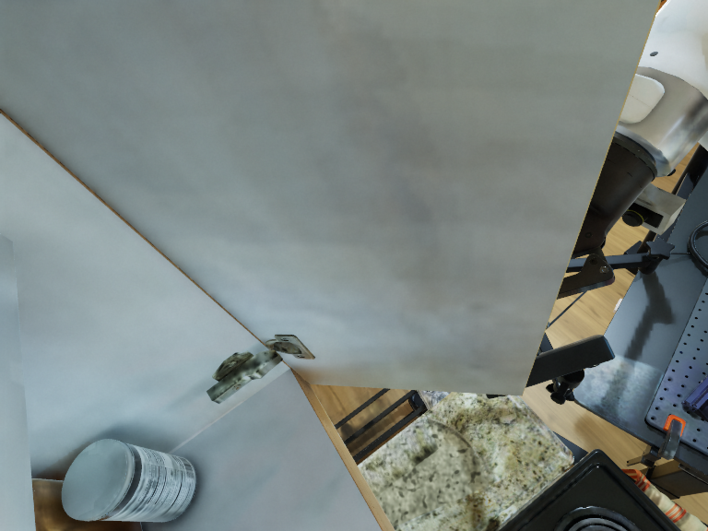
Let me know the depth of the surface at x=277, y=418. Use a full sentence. The distance between the lens and the surface at x=277, y=418 is 43.1 centimetres.
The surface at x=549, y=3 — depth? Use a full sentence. Seen from the camera, the surface at x=549, y=3 lies at a depth of 11.8 centimetres.
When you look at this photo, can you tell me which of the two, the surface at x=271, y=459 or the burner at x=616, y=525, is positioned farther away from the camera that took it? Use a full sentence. Of the pair the surface at x=271, y=459 and the burner at x=616, y=525, the one farther out is the burner at x=616, y=525.
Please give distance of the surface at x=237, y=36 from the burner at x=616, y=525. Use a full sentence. The direct distance between the surface at x=237, y=36 and the burner at x=616, y=525 works out to 99.7 centimetres.
